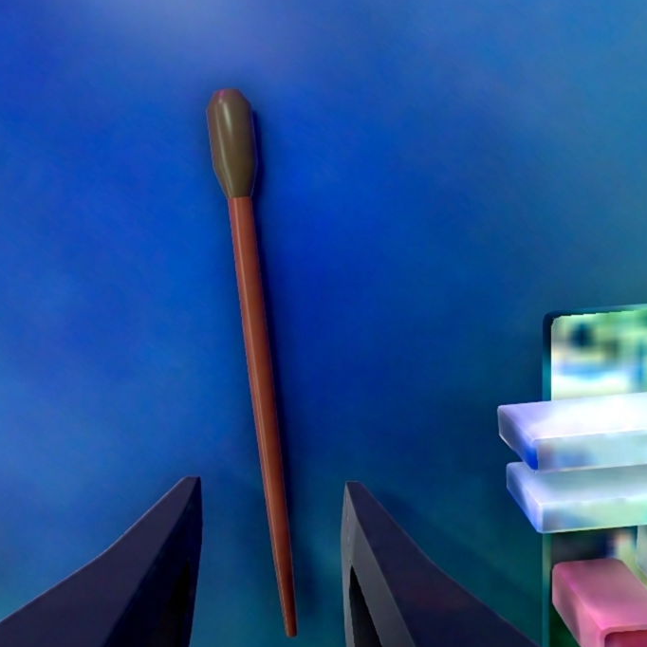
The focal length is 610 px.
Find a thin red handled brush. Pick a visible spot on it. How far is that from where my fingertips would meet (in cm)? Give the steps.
Where the fingertips would meet: at (272, 505), depth: about 11.4 cm
Thin red handled brush: at (231, 139), depth: about 11.3 cm
Ahead = object depth - fingertip depth = 11.3 - 11.4 = -0.1 cm
Right of the fingertips: about -0.8 cm
Down from the fingertips: about -6.8 cm
Distance = sqrt(ahead^2 + right^2 + down^2) = sqrt((-0.1)^2 + (-0.8)^2 + (-6.8)^2) = 6.8 cm
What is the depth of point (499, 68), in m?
0.12
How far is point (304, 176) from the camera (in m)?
0.12
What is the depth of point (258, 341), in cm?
12.3
